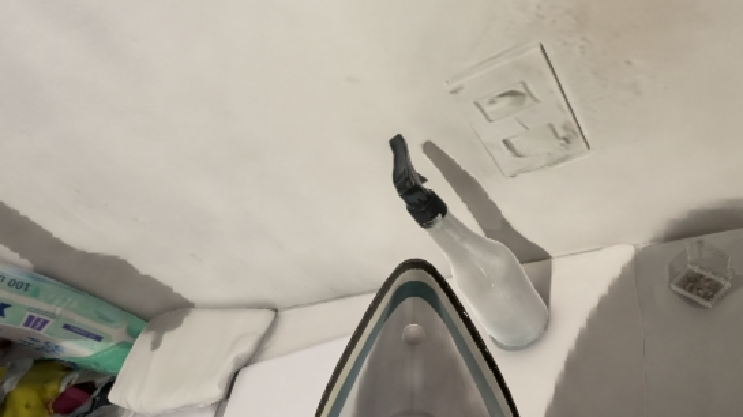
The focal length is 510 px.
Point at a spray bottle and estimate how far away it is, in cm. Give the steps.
Pixel: (495, 292)
Endpoints: (461, 292), (516, 258)
Size in pixels = sqrt((516 - 461)^2 + (292 - 258)^2) = 65 px
Real size ≈ 6.4 cm
Depth = focal length * real size / size in pixels = 510 * 6.4 / 65 = 50.2 cm
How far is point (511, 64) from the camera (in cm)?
40.8
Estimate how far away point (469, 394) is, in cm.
15.3
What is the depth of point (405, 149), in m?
0.436
